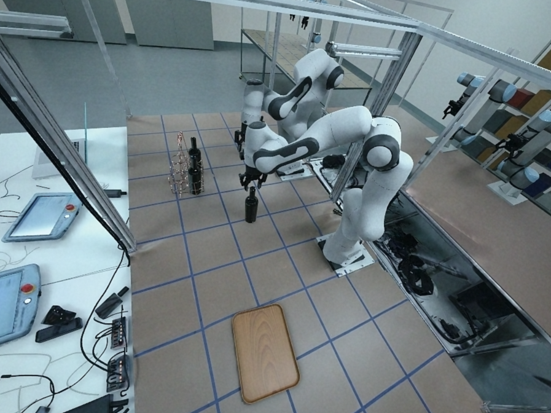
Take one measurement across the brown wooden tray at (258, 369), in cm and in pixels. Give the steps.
Real span ~ 22.0 cm
Opposite edges: (237, 360), (292, 346)
Apparent span = sqrt((292 - 237)**2 + (360 - 346)**2) = 57 px
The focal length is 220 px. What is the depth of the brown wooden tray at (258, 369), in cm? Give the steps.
Depth = focal length * real span / apparent span = 220 * 22.0 / 57 = 84.9 cm
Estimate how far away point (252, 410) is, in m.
0.751
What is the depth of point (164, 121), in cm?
173.6
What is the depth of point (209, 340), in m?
0.858
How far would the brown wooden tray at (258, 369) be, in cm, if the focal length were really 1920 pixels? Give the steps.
Depth = focal length * real span / apparent span = 1920 * 22.0 / 57 = 741.1 cm
